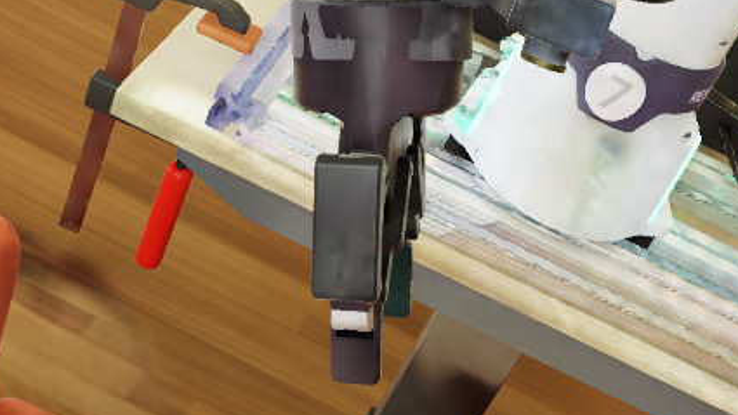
### What's the distance to pixel (386,256) from the camera position?
(A) 23 cm
(B) 113 cm
(C) 11 cm
(D) 52 cm
(D) 52 cm

### So how far away from us is pixel (237,384) in this picture?
(A) 305 cm
(B) 58 cm
(C) 101 cm
(D) 175 cm
(D) 175 cm

### Determine whether pixel (280,14) is positioned at a distance of less than 200 cm from the camera.
(A) No
(B) Yes
(B) Yes

### what depth is pixel (141,249) at
(A) 68 cm
(B) 102 cm
(B) 102 cm

### Calculate the distance from pixel (547,410) to pixel (386,256).
(A) 359 cm
(B) 153 cm
(C) 234 cm
(D) 100 cm
(B) 153 cm

### For this image, determine the depth of pixel (455,2).
(A) 24 cm
(B) 51 cm
(C) 35 cm
(D) 73 cm
(B) 51 cm

